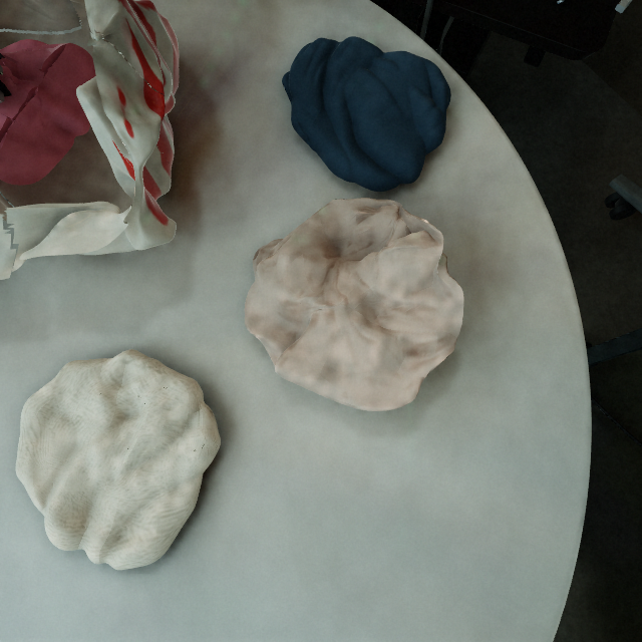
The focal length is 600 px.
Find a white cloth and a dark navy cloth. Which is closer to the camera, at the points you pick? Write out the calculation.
White cloth: pixel (112, 488), depth ≈ 47.5 cm
Dark navy cloth: pixel (403, 100), depth ≈ 57.8 cm
Depths: 47.5 < 57.8
Closer to the camera: white cloth
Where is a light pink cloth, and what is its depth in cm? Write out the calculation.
Location: (341, 268)
Edges: (305, 221), (418, 392)
Apparent span = √((418 − 305)² + (392 − 221)²) = 205 px
Real span ≈ 17.4 cm
Depth = focal length × real span ÷ apparent span = 600 × 17.4 ÷ 205 = 50.9 cm
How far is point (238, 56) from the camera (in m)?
0.626
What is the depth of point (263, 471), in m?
0.503
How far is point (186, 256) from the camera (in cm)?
56.0
